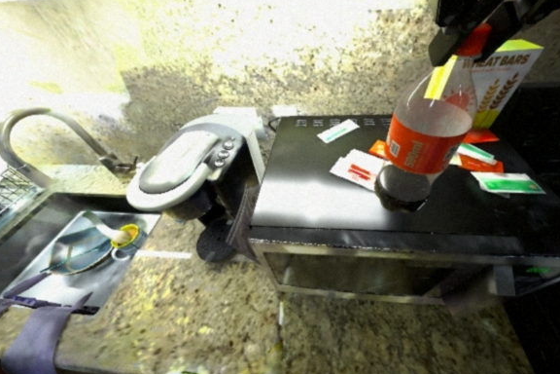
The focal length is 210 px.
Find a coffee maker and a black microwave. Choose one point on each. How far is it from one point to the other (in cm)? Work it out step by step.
Coffee maker: at (216, 154), depth ≈ 43.9 cm
Black microwave: at (331, 247), depth ≈ 29.4 cm
Gap in the image plane ≈ 26.3 cm
Depth gap = 43.9 - 29.4 = 14.5 cm
Total distance = sqrt(gap in the image plane^2 + depth gap^2) = sqrt(26.3^2 + 14.5^2) = 30.0 cm
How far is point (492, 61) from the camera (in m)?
0.348
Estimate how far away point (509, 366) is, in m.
0.402
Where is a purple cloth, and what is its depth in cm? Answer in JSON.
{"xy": [48, 324], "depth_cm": 49.9}
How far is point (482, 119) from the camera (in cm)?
43.0
